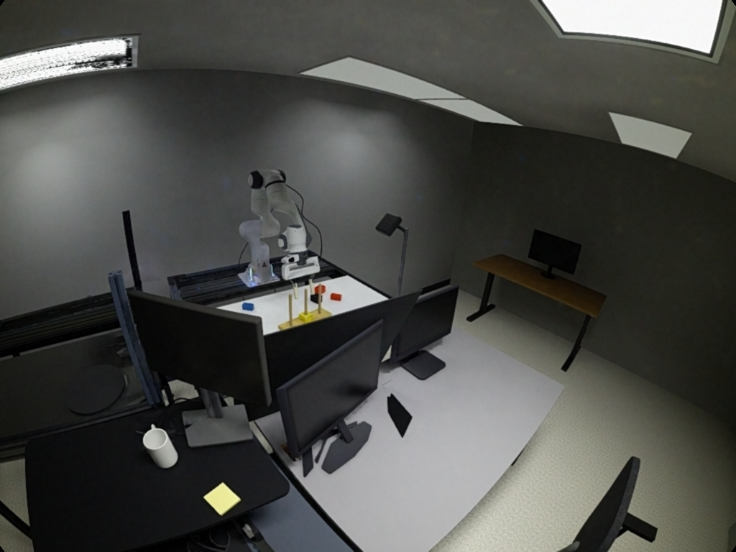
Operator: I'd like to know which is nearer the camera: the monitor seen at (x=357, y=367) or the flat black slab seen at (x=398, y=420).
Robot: monitor
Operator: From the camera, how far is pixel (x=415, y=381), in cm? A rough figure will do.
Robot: 155
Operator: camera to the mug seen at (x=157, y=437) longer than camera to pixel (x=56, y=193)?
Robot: No
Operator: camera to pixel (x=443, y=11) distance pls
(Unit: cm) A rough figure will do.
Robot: 83
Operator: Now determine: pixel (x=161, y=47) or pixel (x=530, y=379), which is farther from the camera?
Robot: pixel (x=530, y=379)
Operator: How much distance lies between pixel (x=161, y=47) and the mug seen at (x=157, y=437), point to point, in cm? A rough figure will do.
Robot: 176
